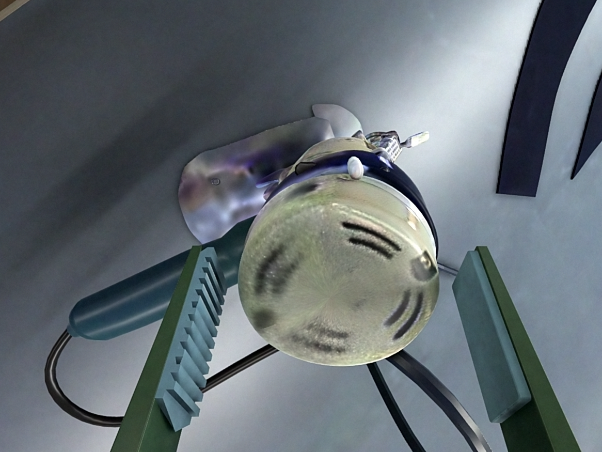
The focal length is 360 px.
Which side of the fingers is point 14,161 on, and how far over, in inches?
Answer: Left: 7.9 in.
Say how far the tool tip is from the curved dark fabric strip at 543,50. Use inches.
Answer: Around 15.9 in.
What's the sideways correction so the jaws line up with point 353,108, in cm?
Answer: Right: 1.9 cm.
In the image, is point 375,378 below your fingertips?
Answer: Yes.
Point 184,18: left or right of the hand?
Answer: Left.
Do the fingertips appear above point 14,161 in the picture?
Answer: No.
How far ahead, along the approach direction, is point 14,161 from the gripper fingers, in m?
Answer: Around 0.102 m.
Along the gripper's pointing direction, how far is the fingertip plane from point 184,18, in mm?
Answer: Around 194 mm.
